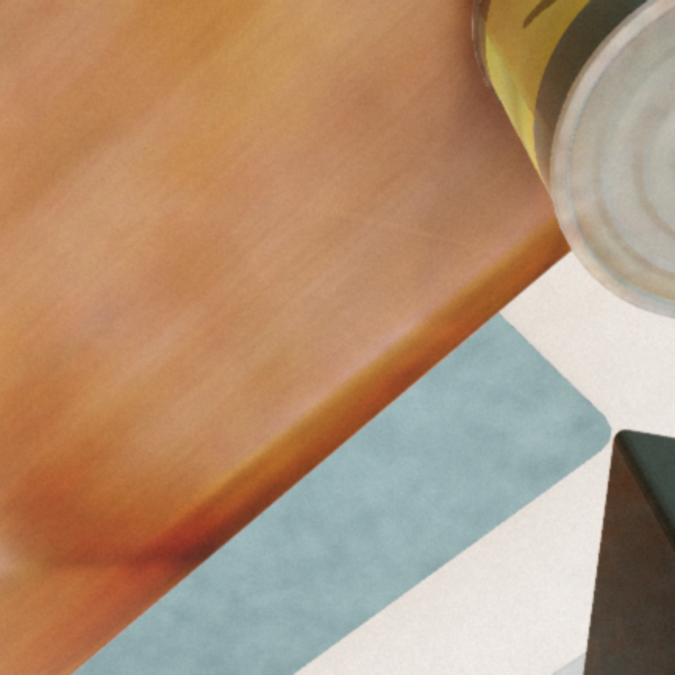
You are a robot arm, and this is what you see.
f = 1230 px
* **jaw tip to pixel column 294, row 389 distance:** 0.132 m
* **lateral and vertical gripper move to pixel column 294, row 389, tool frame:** right 0.003 m / down 0.050 m
